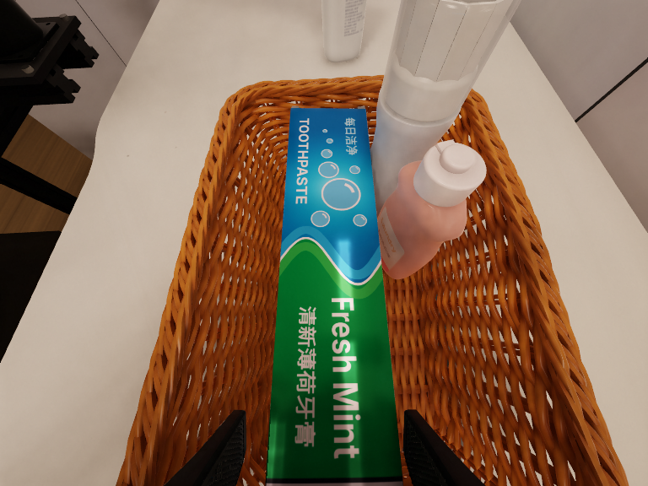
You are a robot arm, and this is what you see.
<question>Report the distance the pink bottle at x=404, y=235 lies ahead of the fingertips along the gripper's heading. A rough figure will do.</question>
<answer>3 centimeters</answer>
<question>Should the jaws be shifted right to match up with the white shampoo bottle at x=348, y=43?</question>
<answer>yep</answer>
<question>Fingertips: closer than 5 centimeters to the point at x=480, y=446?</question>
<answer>nope</answer>
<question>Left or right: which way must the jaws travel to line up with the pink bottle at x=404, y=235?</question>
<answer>right</answer>
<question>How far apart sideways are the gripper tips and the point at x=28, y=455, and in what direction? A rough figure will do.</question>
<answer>left: 21 centimeters</answer>
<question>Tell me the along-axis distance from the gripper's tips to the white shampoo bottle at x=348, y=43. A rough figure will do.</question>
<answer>22 centimeters</answer>
